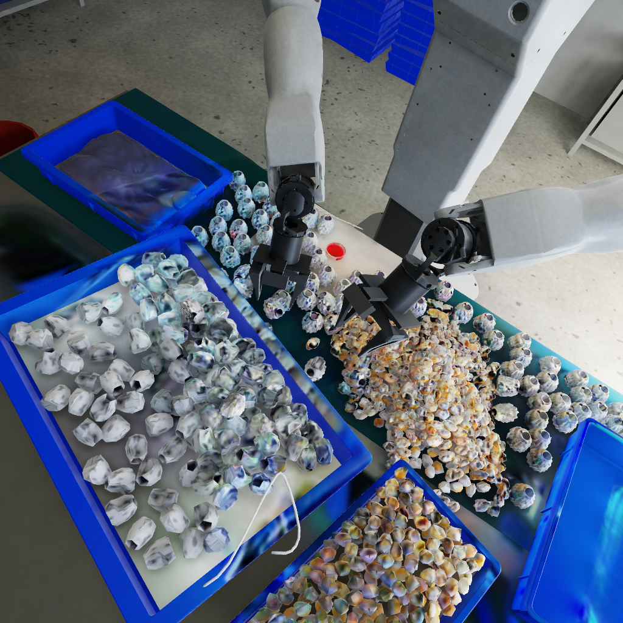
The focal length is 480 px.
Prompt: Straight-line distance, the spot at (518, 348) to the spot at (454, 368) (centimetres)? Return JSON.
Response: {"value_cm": 17.5}

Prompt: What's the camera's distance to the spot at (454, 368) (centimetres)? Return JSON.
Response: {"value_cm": 88.7}

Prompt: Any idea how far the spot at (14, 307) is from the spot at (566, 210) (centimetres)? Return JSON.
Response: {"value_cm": 85.0}

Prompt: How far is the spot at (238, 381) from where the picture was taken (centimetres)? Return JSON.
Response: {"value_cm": 83.5}

